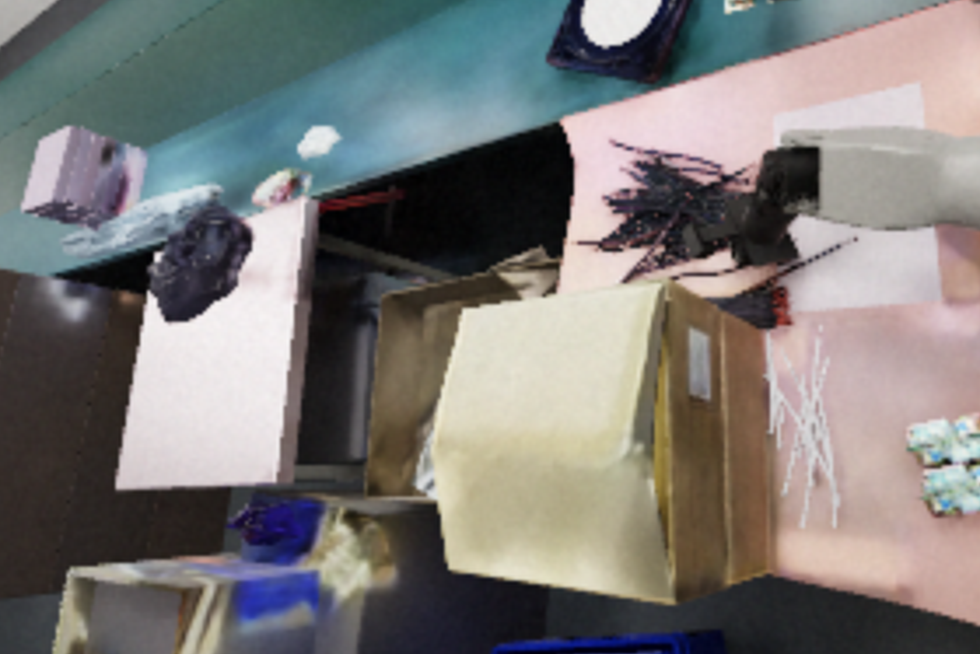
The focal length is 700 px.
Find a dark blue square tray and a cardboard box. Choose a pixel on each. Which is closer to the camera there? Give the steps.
Dark blue square tray: pixel (603, 19), depth ≈ 123.1 cm
Cardboard box: pixel (519, 435), depth ≈ 78.3 cm
Depths: 78.3 < 123.1
Answer: cardboard box
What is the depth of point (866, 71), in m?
0.966
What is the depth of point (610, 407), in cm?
73.0
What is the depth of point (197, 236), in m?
1.803
